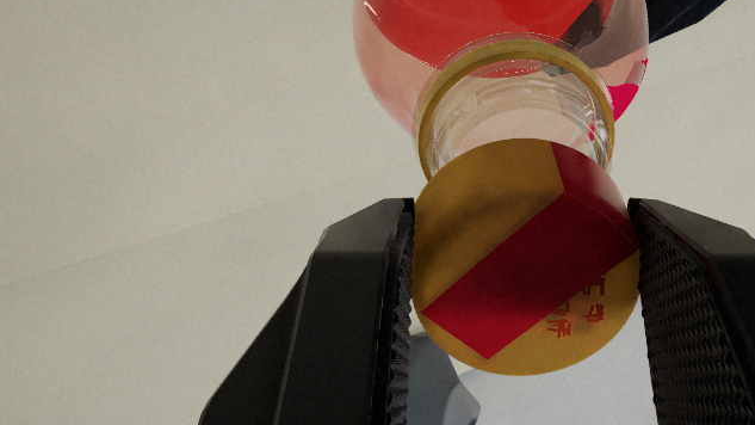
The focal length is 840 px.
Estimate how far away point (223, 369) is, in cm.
48.4
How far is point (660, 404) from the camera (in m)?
0.092
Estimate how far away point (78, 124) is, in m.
0.266
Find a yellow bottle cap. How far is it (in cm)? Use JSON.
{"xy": [483, 246], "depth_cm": 9.9}
